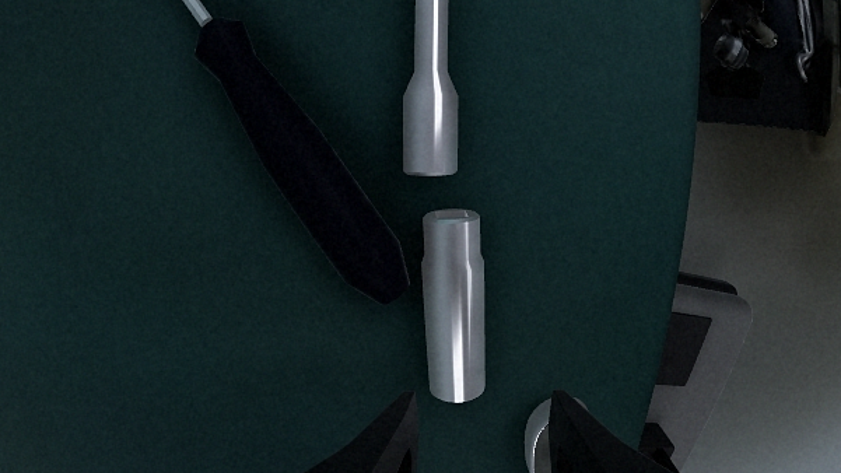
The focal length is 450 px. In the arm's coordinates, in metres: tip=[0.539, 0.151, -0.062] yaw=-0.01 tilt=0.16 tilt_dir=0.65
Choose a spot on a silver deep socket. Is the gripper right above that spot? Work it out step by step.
Silver deep socket: at (449, 356)
Going straight down, the gripper lands at: (468, 342)
Offset right in the image ≈ -0.007 m
Offset up in the image ≈ -0.004 m
Image right, in the arm's axes = (cos(yaw), sin(yaw)) = (cos(-0.01), sin(-0.01)) = (1.000, -0.010)
Image up, in the arm's axes = (-sin(yaw), cos(yaw)) = (0.010, 1.000)
Move = offset right × image right + offset up × image up = -0.007 × (1.000, -0.010) + (-0.004) × (0.010, 1.000) = (-0.007, -0.004) m
New position = tip + move = (0.539, 0.151) + (-0.007, -0.004) = (0.532, 0.147) m
Length of the move = √((-0.007)² + (-0.004)²) = 0.008 m
Lined up (within 0.02 m)? 0.008 < 0.02, so yes
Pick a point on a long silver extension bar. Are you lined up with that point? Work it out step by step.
Long silver extension bar: at (428, 100)
Going straight down, the gripper lands at: (468, 342)
Offset right in the image ≈ -0.011 m
Offset up in the image ≈ 0.077 m
Image right, in the arm's axes = (cos(yaw), sin(yaw)) = (cos(-0.01), sin(-0.01)) = (1.000, -0.010)
Image up, in the arm's axes = (-sin(yaw), cos(yaw)) = (0.010, 1.000)
Move = offset right × image right + offset up × image up = -0.011 × (1.000, -0.010) + 0.077 × (0.010, 1.000) = (-0.010, 0.077) m
New position = tip + move = (0.539, 0.151) + (-0.010, 0.077) = (0.529, 0.228) m
Length of the move = √((-0.010)² + 0.077²) = 0.078 m
Lined up (within 0.02 m)? 0.078 ≥ 0.02, so no
